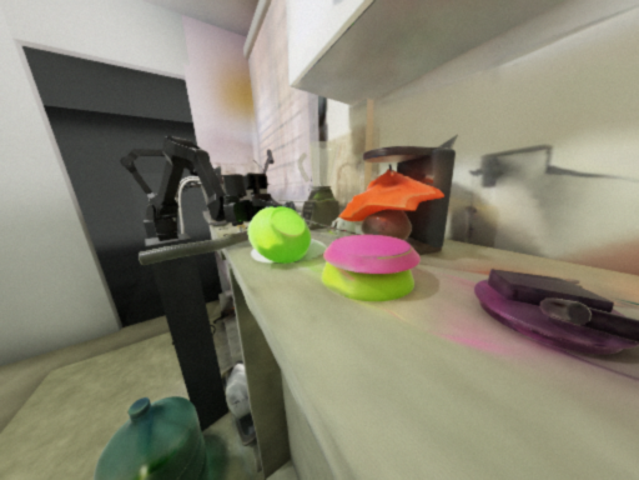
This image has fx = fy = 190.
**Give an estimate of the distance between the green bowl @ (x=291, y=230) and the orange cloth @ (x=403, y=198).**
About 26.3 cm.

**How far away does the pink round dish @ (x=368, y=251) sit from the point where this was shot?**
About 32.9 cm.

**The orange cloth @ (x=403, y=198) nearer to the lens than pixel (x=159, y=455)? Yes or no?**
Yes.

